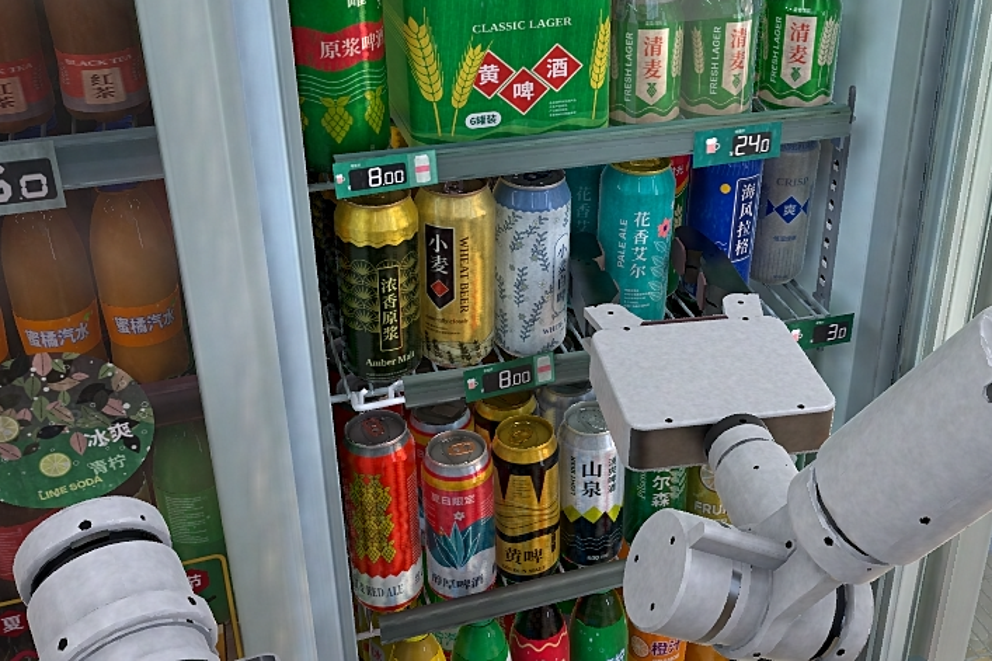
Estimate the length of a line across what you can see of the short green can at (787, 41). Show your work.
True span ≈ 6.4 cm
Edges: (761, 39), (837, 45)
Span in pixels = √((837 - 761)² + (45 - 39)²) = 76 px
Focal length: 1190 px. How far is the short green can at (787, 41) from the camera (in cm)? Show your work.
Distance = focal length × true span / span in pixels = 1190 × 6.4 / 76 = 100.2 cm
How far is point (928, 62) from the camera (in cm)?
97.7
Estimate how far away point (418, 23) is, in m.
0.862
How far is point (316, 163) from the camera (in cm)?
88.6
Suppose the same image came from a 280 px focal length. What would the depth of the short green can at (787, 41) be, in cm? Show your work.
Distance = focal length × true span / span in pixels = 280 × 6.4 / 76 = 23.6 cm
